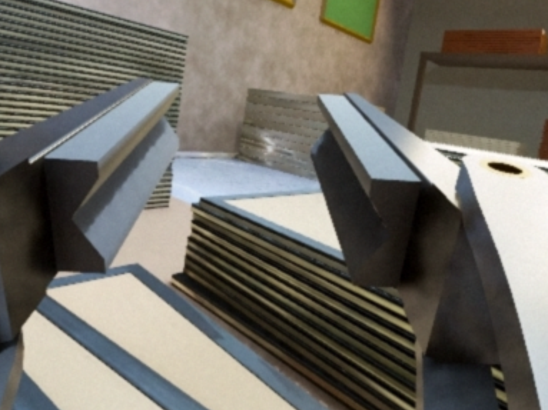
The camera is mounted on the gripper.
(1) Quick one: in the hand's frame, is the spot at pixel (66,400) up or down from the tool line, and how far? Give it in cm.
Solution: down: 19.6 centimeters
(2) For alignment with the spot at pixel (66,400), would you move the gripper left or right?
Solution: left
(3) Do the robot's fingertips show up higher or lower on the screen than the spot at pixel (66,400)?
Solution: higher
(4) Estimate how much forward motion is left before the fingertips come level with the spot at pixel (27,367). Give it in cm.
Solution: 9.4 centimeters
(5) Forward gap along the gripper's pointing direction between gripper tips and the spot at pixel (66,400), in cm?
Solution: 6.9 centimeters
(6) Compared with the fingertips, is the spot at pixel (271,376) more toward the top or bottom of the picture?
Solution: bottom
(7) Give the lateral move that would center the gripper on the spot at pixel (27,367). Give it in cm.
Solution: left: 15.4 centimeters
